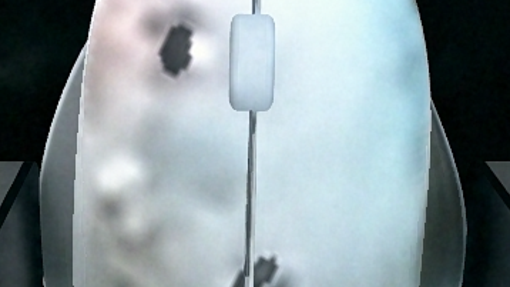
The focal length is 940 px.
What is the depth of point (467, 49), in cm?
16.3
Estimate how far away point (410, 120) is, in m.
0.127
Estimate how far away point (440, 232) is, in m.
0.148
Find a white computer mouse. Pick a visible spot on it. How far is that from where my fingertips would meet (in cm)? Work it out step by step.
Where the fingertips would meet: at (253, 215), depth ≈ 15.5 cm
White computer mouse: at (235, 119), depth ≈ 12.6 cm
Forward = object depth - fingertip depth = 12.6 - 15.5 = -2.9 cm
Right of the fingertips ≈ -0.3 cm
Down from the fingertips ≈ -1.6 cm
Distance = sqrt(forward^2 + right^2 + down^2) = sqrt((-2.9)^2 + (-0.3)^2 + (-1.6)^2) = 3.3 cm
